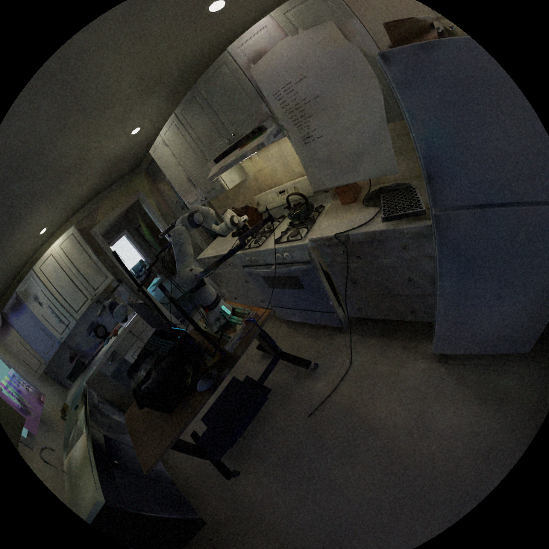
**Question:** Looking at this photo, what's the depth of pixel (299, 148), in inches? Roughly is fine.
**Answer:** 45

**Question:** What's the as-the-crow-flies distance from the oven door at (296, 292) to the laptop at (156, 346), in inches? Roughly is fine.
**Answer:** 42

**Question:** the oven door at (296, 292) or the cabinet door at (242, 116) nearer to camera
**Answer:** cabinet door

**Question:** Looking at this photo, would you say pixel (228, 232) is nearer to the camera than pixel (139, 286)? (Y/N)
**Answer:** N

**Question:** What is the Euclidean distance between the cabinet door at (242, 116) and pixel (299, 148), in inches? Roughly is fine.
**Answer:** 19

**Question:** Pixel (180, 248) is it farther from camera than pixel (236, 162)? (Y/N)
**Answer:** N

